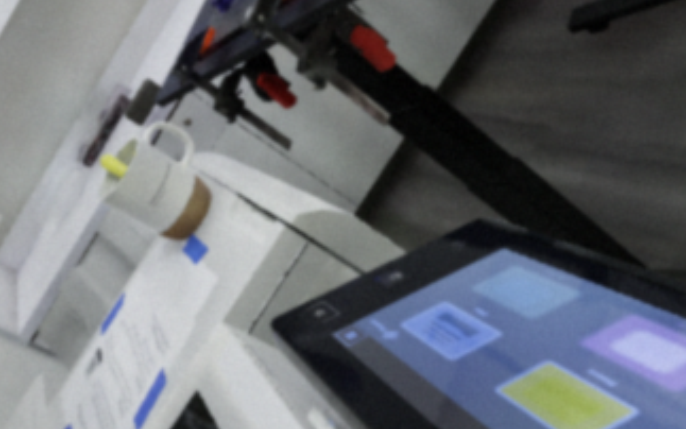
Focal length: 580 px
Where along the depth axis is the white paper at pixel [175, 281], counting from the camera? Measure in feet. Answer in JSON.
Answer:
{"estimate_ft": 2.1}
Which is farther from the spot the photo was taken from, pixel [13, 289] or the white mug at pixel [156, 196]? Answer in JSON.
Answer:
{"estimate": "pixel [13, 289]"}
Report the depth value at pixel [285, 398]. Measure in feet. Answer in JSON.
Answer:
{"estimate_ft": 1.4}
What is the depth value of pixel [655, 9]? Measure in feet. Answer in JSON.
Answer:
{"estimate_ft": 5.9}
How far into the scene is pixel [119, 90], counting from the camera? Measure in feet. Answer in JSON.
Answer:
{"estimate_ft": 6.5}
I'm wondering how far the white mug at pixel [156, 196] is from pixel [585, 194]. Measure in feet. Answer in JSON.
Answer:
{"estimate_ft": 4.1}
I'd like the distance from the camera to pixel [585, 194]. Measure in feet. Answer in JSON.
Answer:
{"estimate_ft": 5.4}
